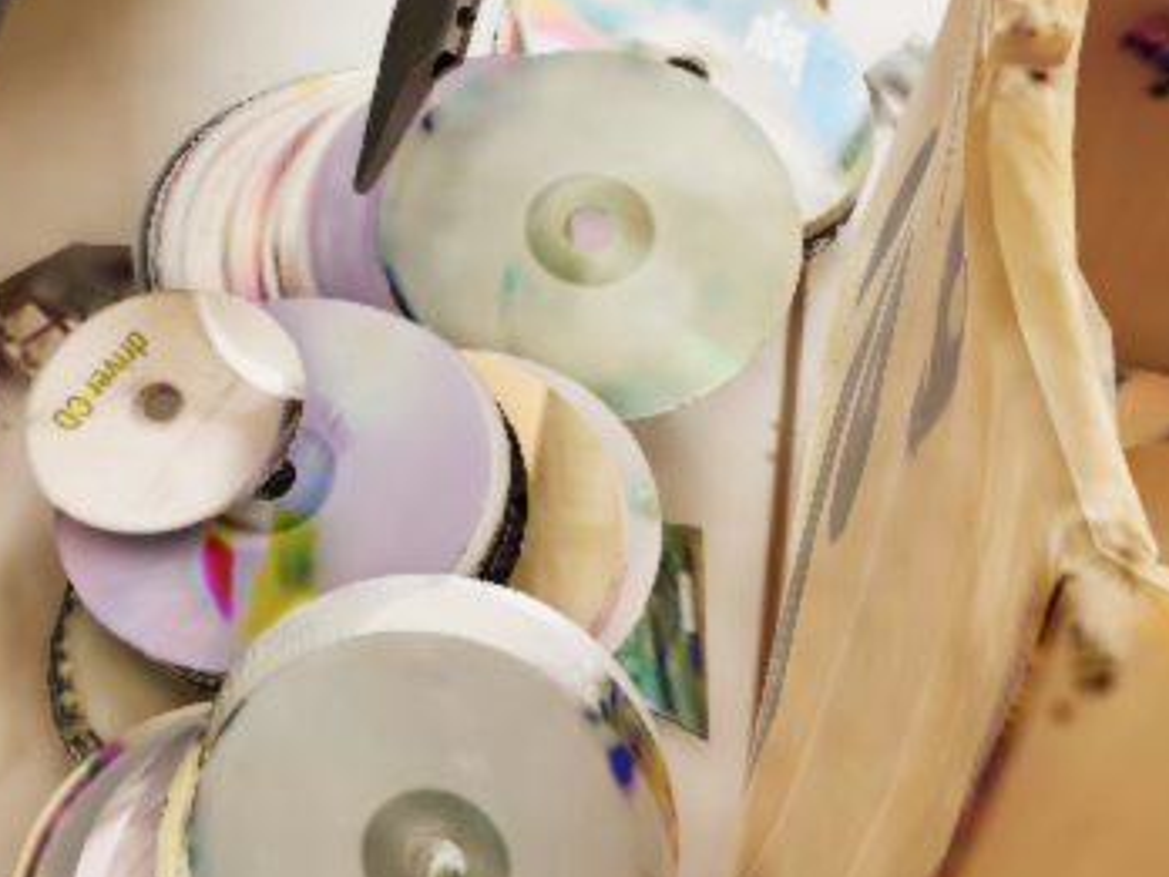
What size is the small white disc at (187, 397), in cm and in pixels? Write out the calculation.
True size ~ 8.0 cm
Edge pixels: (30, 476), (292, 346)
Size in pixels = sqrt((292 - 30)**2 + (476 - 346)**2) = 292 px
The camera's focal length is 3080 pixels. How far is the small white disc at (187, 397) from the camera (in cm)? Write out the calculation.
Depth = focal length * true size / size in pixels = 3080 * 8.0 / 292 = 84.4 cm
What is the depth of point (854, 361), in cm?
74.6
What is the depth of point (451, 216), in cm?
87.9
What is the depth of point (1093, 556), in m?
0.45
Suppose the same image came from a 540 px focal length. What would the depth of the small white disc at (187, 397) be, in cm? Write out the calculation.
Depth = focal length * true size / size in pixels = 540 * 8.0 / 292 = 14.8 cm
